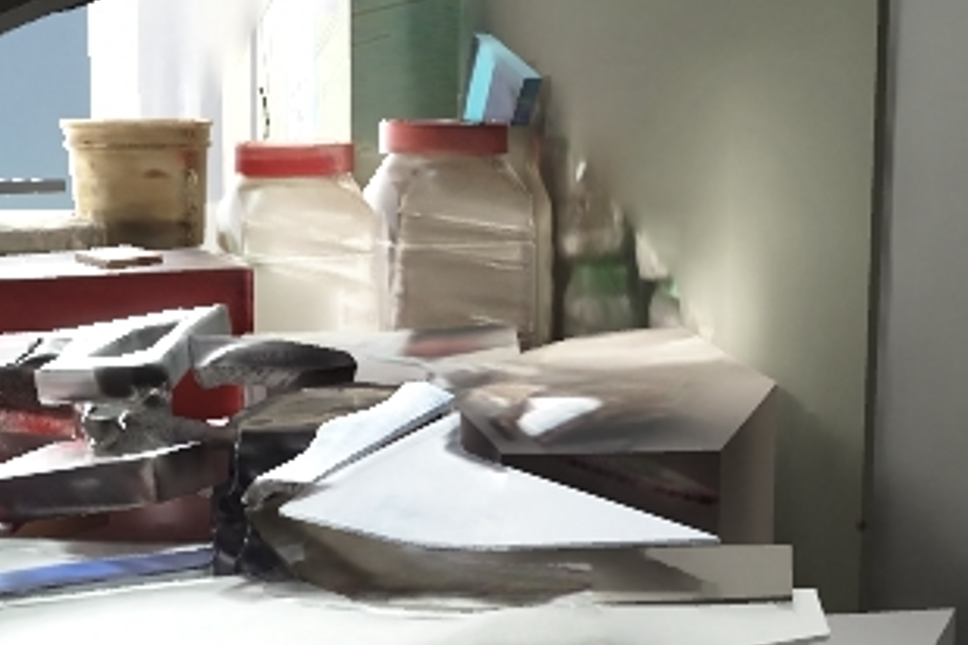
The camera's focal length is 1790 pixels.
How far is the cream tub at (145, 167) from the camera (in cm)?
145.4
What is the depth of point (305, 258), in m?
1.485
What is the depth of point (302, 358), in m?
1.064
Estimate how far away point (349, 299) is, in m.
1.504
